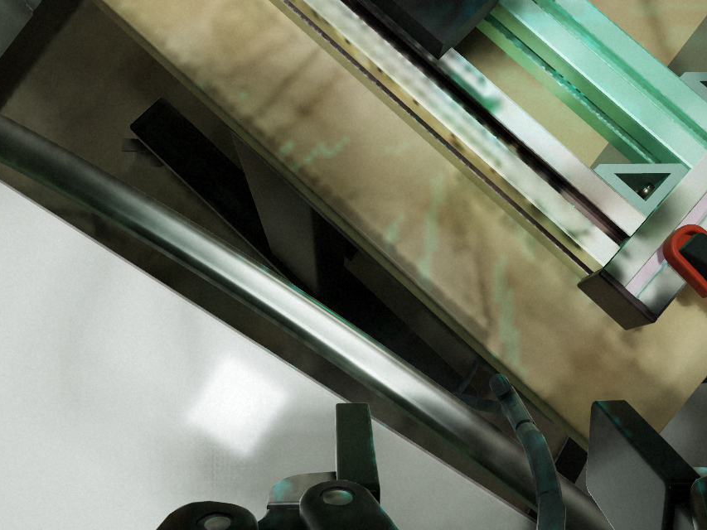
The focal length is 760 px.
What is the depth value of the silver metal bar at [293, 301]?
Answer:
32.5 centimetres
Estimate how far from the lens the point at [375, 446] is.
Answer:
22.0 centimetres
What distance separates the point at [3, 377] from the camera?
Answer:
22.0 centimetres
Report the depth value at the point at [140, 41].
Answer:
46.9 centimetres
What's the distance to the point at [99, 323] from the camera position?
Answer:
22.4 centimetres
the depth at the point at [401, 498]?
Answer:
21.8 centimetres
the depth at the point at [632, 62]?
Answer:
42.1 centimetres
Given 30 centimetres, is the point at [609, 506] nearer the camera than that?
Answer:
yes
